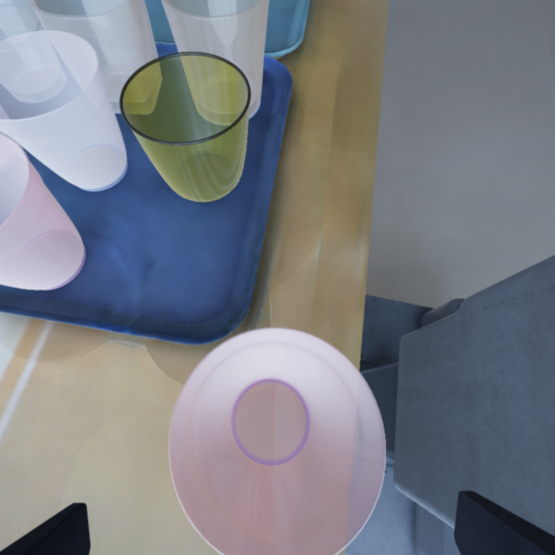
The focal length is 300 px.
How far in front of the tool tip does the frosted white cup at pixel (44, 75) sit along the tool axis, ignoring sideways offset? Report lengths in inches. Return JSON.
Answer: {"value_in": 6.0}
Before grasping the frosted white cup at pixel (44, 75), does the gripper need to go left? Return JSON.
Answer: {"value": true}
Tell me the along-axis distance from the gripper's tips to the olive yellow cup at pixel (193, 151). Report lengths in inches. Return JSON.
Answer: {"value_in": 4.2}
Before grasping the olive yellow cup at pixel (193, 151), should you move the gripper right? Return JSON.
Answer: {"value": false}
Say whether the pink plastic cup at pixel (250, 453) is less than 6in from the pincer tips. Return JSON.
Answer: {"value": true}
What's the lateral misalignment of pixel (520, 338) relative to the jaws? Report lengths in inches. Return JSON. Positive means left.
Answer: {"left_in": -6.3}
